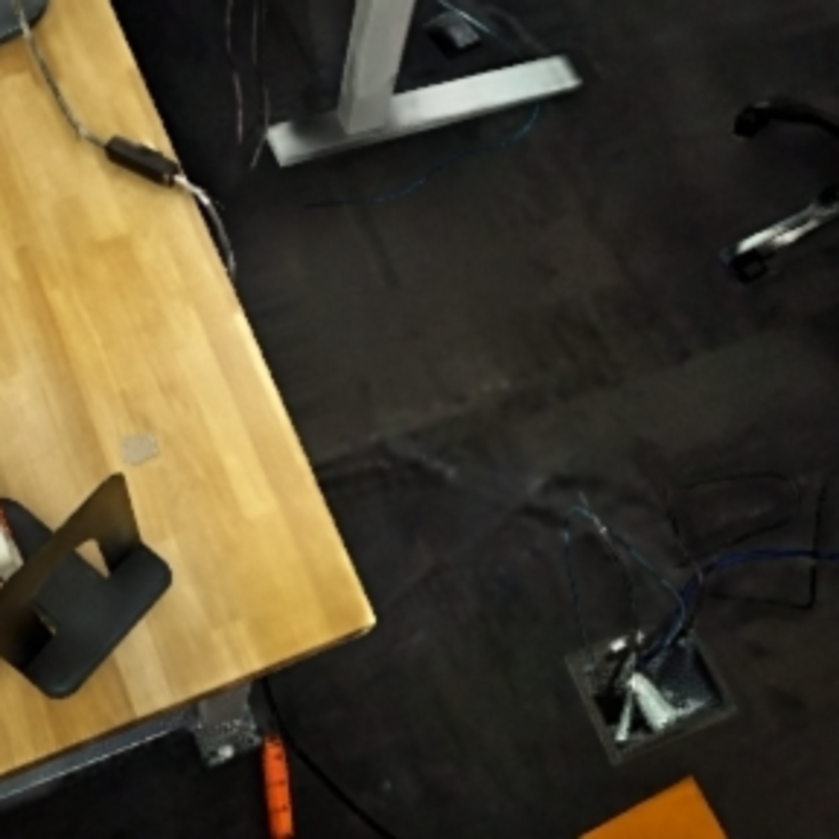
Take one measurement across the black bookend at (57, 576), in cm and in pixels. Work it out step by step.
Physical size ≈ 12.9 cm
Edge pixels: (21, 504), (101, 663)
Size in the image = √((101 - 21)² + (663 - 504)²) = 178 px
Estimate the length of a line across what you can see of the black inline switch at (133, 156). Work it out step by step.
Physical size ≈ 6.7 cm
Edge pixels: (105, 143), (174, 175)
Size in the image = √((174 - 105)² + (175 - 143)²) = 76 px
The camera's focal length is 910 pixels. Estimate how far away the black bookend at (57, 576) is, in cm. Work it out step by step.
Depth = focal length · physical size / size in the image = 910 · 12.9 / 178 = 65.9 cm
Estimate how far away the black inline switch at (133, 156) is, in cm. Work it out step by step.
Depth = focal length · physical size / size in the image = 910 · 6.7 / 76 = 80.2 cm
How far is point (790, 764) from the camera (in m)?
1.381
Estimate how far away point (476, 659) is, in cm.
139.6
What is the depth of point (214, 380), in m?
0.722
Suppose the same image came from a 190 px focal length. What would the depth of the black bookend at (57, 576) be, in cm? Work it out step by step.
Depth = focal length · physical size / size in the image = 190 · 12.9 / 178 = 13.8 cm
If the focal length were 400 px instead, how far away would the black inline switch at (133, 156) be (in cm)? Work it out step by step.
Depth = focal length · physical size / size in the image = 400 · 6.7 / 76 = 35.3 cm
